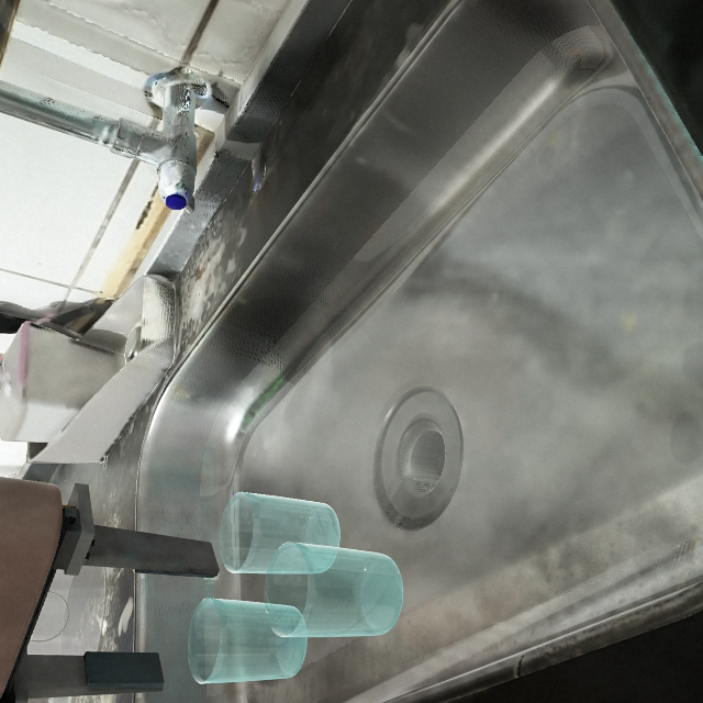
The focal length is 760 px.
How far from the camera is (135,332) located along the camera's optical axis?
72.4cm

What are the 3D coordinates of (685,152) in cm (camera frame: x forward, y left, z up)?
(26.7, -11.7, 7.0)

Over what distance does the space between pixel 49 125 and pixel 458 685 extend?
1.392 ft

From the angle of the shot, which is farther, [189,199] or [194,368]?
[194,368]

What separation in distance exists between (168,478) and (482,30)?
18.75 inches

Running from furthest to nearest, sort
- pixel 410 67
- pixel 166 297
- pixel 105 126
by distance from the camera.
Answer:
1. pixel 166 297
2. pixel 105 126
3. pixel 410 67

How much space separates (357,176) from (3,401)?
428 mm

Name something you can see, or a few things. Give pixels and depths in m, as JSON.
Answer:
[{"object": "faucet fitting", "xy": [170, 181], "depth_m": 0.532}, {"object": "light grey sink caddy", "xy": [136, 379], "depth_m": 0.698}, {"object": "glass", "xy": [303, 589], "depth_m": 0.494}, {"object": "steel sink", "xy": [288, 266], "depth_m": 0.573}, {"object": "chrome tap", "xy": [44, 110], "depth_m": 0.499}]

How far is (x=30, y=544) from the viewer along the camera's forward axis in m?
0.340

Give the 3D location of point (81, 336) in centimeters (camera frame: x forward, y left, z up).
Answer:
(77.7, 27.4, 1.5)

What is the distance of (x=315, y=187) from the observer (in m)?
0.515

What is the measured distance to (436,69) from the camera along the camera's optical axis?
1.458 feet

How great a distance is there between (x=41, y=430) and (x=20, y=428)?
0.75 inches

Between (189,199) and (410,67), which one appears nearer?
(410,67)

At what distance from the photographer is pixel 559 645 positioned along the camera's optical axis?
0.883 feet

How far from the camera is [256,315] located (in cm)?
61.7

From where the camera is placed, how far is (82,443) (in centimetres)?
76.9

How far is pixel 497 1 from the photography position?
40.9 cm
